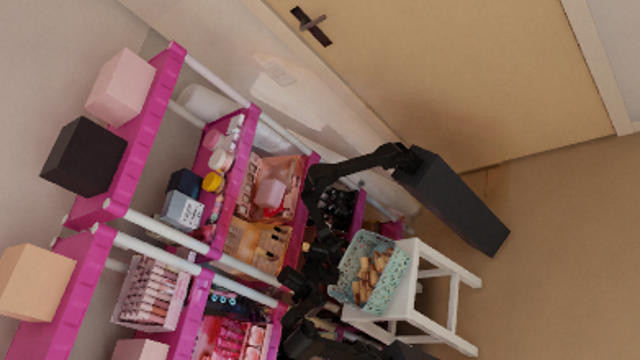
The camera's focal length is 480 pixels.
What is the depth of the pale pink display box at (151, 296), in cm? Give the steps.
Real size: about 19.9 cm
Opposite edges: (141, 330), (161, 268)
Size in pixels = sqrt((161 - 141)^2 + (330 - 268)^2) = 65 px
Distance from the camera = focal length * real size / size in pixels = 480 * 19.9 / 65 = 147.0 cm
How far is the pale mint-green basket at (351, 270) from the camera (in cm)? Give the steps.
Real size: about 27.8 cm
Opposite edges: (352, 308), (387, 237)
Size in pixels = sqrt((387 - 352)^2 + (308 - 237)^2) = 79 px
Distance from the camera = focal length * real size / size in pixels = 480 * 27.8 / 79 = 168.9 cm
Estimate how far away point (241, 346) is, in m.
1.570
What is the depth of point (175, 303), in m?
1.411
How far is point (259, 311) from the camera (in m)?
1.643
